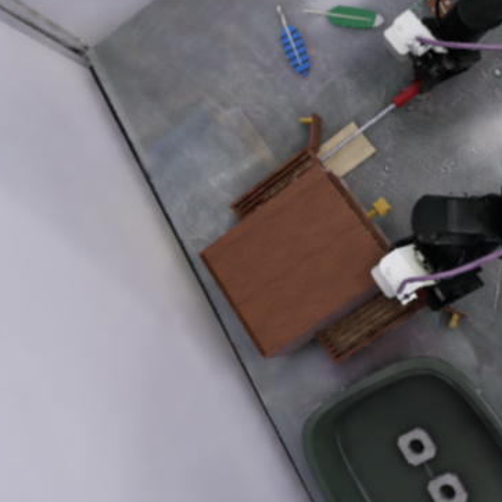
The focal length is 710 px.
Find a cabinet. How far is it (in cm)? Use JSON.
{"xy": [304, 237], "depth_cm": 99.6}
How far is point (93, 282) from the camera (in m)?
0.969
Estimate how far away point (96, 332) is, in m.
0.902
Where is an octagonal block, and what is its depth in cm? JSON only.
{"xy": [441, 479], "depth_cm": 96.4}
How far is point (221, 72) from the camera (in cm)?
121.6
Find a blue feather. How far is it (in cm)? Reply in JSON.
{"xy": [291, 39], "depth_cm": 116.0}
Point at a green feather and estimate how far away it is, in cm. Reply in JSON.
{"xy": [362, 21], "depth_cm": 111.1}
